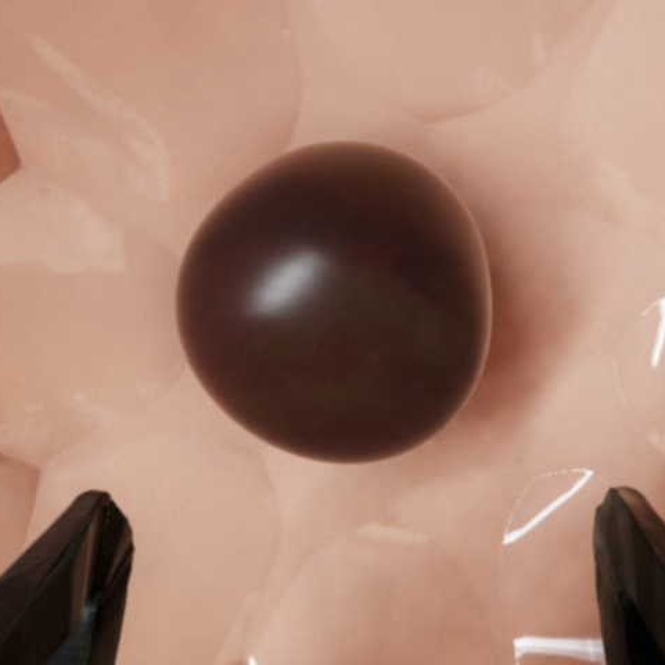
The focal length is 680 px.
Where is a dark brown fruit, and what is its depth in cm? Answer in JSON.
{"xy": [315, 265], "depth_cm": 10.3}
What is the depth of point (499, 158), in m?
0.153
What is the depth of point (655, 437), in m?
0.163
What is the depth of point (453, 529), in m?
0.177
